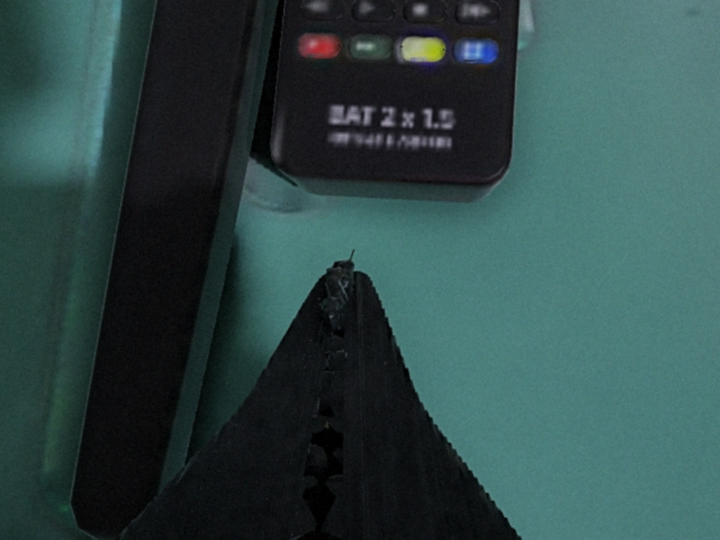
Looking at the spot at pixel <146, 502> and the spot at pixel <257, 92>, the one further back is the spot at pixel <257, 92>.
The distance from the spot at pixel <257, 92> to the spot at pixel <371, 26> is one inch.
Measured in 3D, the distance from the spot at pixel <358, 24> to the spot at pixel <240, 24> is one inch.
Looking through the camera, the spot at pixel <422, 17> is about five inches away.
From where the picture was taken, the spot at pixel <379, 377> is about three inches away.
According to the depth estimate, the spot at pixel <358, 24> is five inches from the camera.
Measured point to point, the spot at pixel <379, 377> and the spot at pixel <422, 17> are three inches apart.
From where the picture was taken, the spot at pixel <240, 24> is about five inches away.
